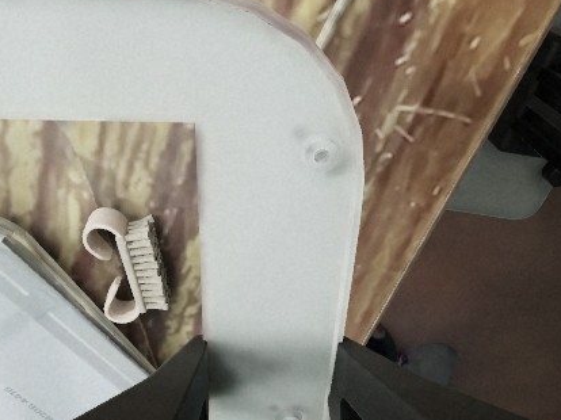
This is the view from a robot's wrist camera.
the small brush left-right offset from the fingertips ... Left: 5.3 cm.
fingertip approach distance the small brush ... 13.0 cm.
